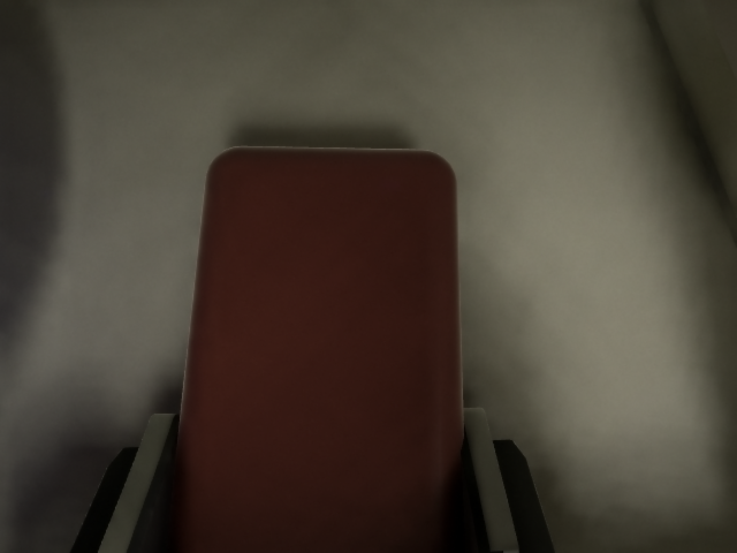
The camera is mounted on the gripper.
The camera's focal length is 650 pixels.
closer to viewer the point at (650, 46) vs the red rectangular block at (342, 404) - The red rectangular block at (342, 404).
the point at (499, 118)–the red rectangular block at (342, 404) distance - 11.2 centimeters.
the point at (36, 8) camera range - 20.2 centimeters.
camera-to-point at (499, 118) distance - 19.4 centimeters.
